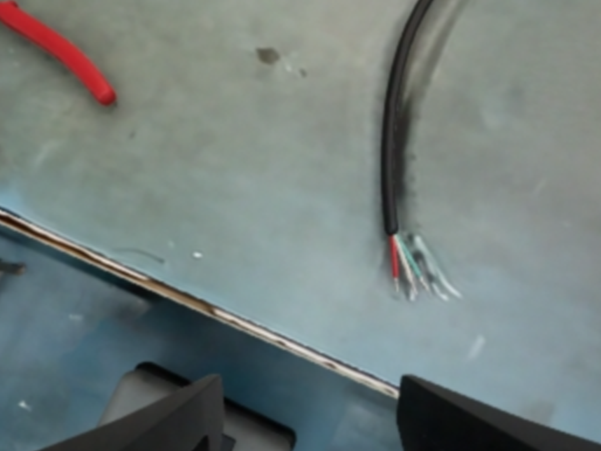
Q1. If I'm looking through this camera, how far away is the black cable at (390, 152)? Use centimetres. Answer in a sentence.
A1. Its depth is about 19.5 cm.

Q2. i need the depth for pixel (439, 341)
Use centimetres. Answer in a sentence.
A2. It's 16.7 cm away.

Q3. Pixel (495, 326) — depth? Use centimetres. Tell me briefly.
A3. Roughly 17.0 cm from the viewpoint.

Q4. dist the black cable at (390, 152) to pixel (44, 266)? Use centimetres. Tell me briefly.
A4. 121.3 cm

Q5. Guess how far pixel (399, 69) is from the lens. Use centimetres. Tell me briefly.
A5. Roughly 20.8 cm from the viewpoint.

Q6. please estimate depth for pixel (425, 165)
Use centimetres. Answer in a sentence.
A6. Pixel (425, 165) sits about 20.2 cm away.

